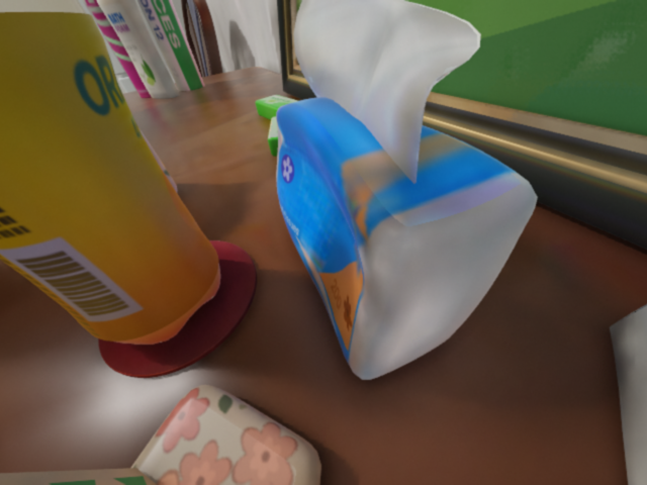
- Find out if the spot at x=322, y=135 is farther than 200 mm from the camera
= no
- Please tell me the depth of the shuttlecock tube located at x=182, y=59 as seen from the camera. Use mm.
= 565
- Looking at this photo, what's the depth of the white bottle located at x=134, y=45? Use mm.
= 494
